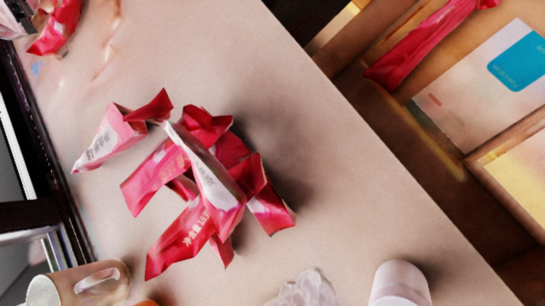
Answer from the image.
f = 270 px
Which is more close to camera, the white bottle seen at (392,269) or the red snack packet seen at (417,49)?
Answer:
white bottle
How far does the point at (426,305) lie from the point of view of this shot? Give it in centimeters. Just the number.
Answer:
18.7
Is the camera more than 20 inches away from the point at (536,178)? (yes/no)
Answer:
No.
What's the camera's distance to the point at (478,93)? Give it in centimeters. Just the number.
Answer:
34.1
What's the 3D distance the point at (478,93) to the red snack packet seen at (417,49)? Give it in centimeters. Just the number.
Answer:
9.3
